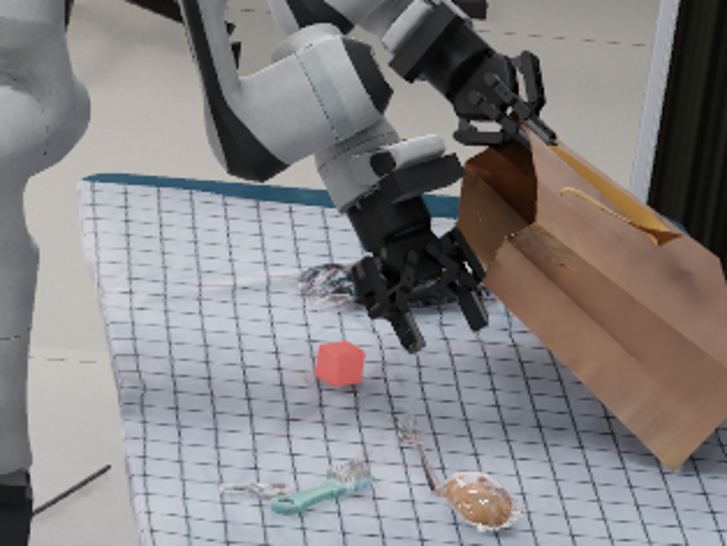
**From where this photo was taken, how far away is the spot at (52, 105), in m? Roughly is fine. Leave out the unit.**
4.3

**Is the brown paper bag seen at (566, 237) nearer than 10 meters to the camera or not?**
Yep

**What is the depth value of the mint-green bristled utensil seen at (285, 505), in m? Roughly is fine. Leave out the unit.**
4.4

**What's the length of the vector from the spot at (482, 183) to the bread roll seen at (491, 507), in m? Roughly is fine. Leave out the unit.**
0.6

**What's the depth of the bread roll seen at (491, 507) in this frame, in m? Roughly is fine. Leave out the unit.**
4.4

